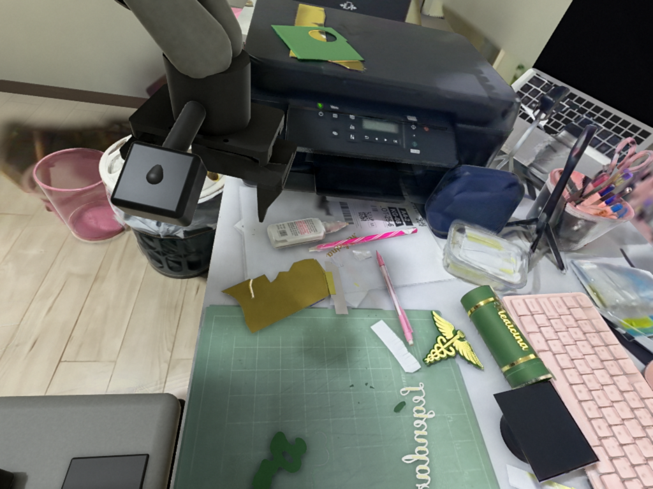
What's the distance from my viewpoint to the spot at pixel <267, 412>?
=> Approx. 13.4 inches.
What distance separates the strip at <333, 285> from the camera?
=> Approx. 17.9 inches.
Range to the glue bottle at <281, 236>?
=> Approx. 18.7 inches.
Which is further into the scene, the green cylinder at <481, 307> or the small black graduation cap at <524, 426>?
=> The green cylinder.
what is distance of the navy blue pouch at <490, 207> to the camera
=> Approx. 20.5 inches.
